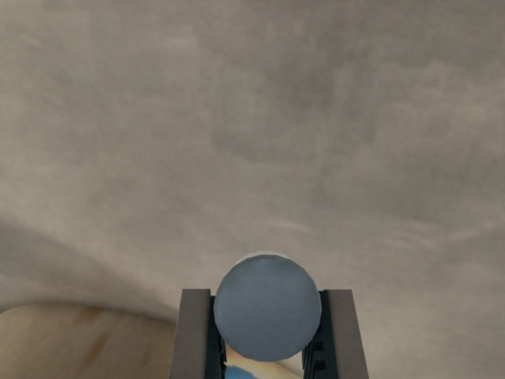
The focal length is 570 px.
Tell me the width of the small blue cylinder in the real world.

~21 millimetres

Need depth of the small blue cylinder from the camera.

~109 millimetres

